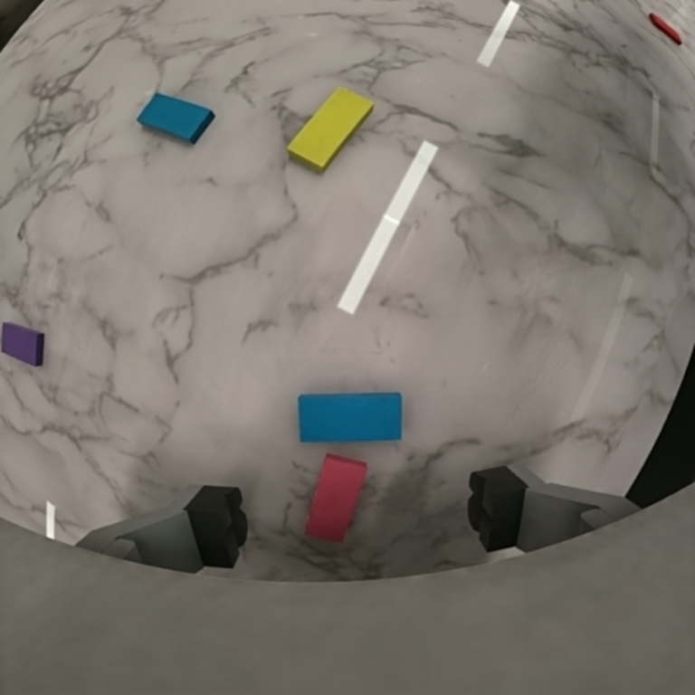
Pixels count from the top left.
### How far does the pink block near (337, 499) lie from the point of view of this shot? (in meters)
0.142 m

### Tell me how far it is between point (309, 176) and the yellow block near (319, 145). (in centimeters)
1.5 cm

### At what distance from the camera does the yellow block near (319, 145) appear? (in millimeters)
130 mm

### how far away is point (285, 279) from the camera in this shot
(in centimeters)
14.1 cm

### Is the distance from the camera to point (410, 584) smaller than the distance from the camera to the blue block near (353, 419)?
Yes

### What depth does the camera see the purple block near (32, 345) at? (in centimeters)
13.5 cm

